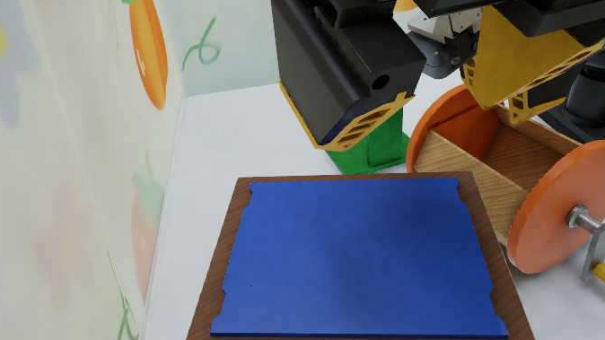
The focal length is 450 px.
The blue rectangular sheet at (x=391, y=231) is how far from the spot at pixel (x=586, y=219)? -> about 22.0 centimetres
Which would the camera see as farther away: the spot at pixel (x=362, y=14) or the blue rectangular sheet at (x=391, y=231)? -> the blue rectangular sheet at (x=391, y=231)
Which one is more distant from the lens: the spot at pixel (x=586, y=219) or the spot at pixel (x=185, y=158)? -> the spot at pixel (x=185, y=158)
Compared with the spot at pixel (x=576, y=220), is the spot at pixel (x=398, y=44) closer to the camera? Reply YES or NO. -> YES
